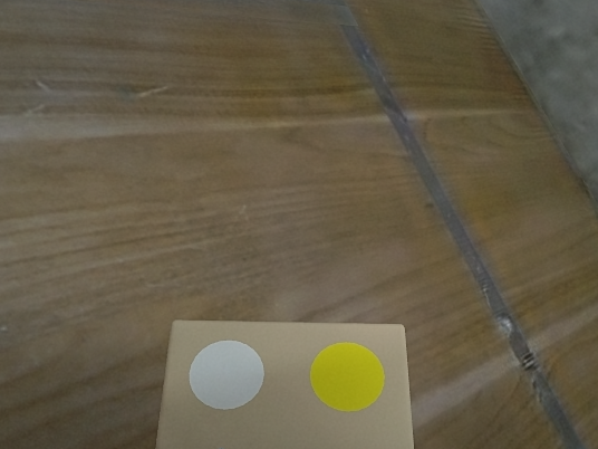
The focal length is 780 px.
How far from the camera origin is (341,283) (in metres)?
0.403

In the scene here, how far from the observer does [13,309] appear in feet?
0.916

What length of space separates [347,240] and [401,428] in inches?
10.70

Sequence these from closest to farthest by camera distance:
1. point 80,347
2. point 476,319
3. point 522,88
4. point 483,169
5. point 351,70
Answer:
point 80,347 → point 476,319 → point 351,70 → point 483,169 → point 522,88

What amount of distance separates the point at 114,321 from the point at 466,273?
252 mm

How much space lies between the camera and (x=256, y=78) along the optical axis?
437mm

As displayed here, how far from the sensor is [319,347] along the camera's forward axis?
16.2 cm

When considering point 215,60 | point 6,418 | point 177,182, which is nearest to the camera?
point 6,418

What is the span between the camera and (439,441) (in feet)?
1.294

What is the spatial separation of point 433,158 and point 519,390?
0.161 meters

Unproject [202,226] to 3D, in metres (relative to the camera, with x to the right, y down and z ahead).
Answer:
(-0.044, 0.001, 0.358)

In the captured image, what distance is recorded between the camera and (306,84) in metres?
0.467

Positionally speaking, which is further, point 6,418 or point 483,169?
point 483,169

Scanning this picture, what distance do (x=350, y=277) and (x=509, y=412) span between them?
5.00 inches

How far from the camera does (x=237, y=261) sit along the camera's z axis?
0.361 meters

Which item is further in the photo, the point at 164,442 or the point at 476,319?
the point at 476,319

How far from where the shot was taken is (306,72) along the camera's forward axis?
0.473 m

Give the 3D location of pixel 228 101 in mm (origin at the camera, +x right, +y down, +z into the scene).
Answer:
(-37, -65, 411)

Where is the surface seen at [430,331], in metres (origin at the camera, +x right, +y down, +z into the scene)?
(0.072, 0.059, 0.433)

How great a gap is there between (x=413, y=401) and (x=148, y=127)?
18.8 cm

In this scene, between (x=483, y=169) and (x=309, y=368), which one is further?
(x=483, y=169)

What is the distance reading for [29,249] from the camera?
0.294 m
